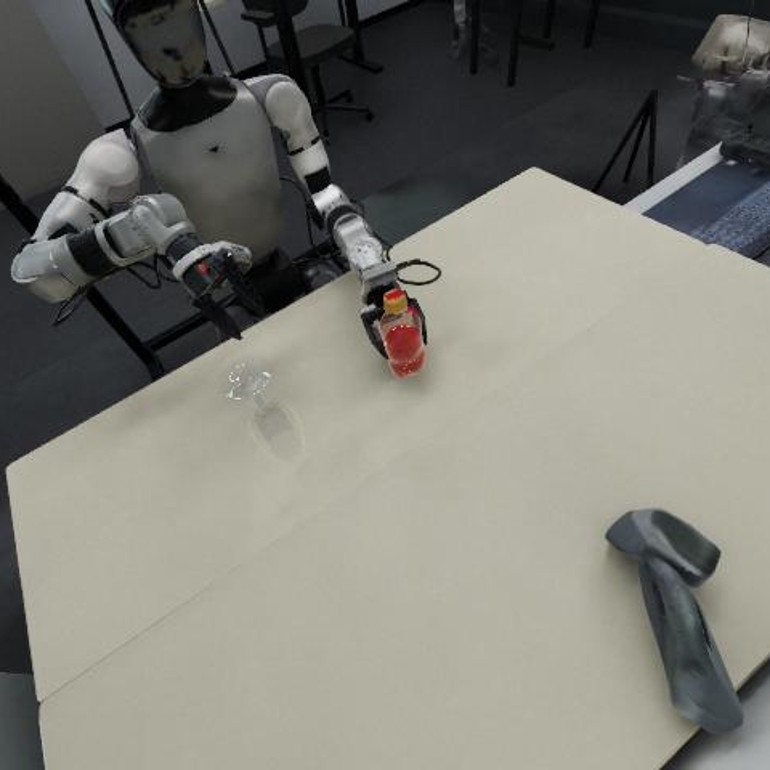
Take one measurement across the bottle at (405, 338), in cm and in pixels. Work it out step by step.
True span ≈ 5.6 cm
Edges: (383, 344), (421, 335)
Apparent span = √((421 - 383)² + (344 - 335)²) = 39 px
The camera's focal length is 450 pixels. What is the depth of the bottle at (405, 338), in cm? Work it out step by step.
Distance = focal length × true span / apparent span = 450 × 5.6 / 39 = 64.6 cm
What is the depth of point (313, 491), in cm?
63.0
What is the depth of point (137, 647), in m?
0.549
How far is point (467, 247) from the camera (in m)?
0.880
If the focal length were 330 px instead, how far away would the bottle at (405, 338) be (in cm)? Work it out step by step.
Distance = focal length × true span / apparent span = 330 × 5.6 / 39 = 47.4 cm
